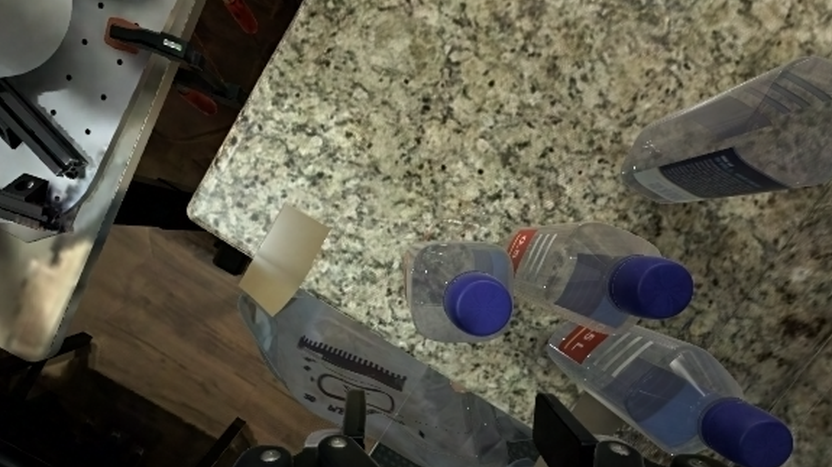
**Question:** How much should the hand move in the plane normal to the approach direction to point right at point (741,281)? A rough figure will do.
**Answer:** The gripper is lined up with point (741,281) once it moves 31 centimeters to the right and 2 centimeters up.

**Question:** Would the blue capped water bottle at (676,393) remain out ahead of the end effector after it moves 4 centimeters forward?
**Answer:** yes

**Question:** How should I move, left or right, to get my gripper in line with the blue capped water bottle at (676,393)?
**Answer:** To bring the tool in line with the blue capped water bottle at (676,393), nudge it right.

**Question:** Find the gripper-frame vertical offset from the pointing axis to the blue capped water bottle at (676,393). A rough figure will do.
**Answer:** In the gripper frame, the vertical correction needed to align with the blue capped water bottle at (676,393) is 2 centimeters down.

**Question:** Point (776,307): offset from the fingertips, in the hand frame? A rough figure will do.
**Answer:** The hand-frame displacement from the fingertips to point (776,307) is 31 centimeters to the right, 1 centimeter up and 16 centimeters forward.

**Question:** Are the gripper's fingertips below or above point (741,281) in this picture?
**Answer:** In the picture, the gripper's fingertips are below point (741,281).

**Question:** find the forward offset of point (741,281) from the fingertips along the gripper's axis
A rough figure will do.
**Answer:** Only counting the approach direction, point (741,281) is forward of the fingertip plane by 20 centimeters.

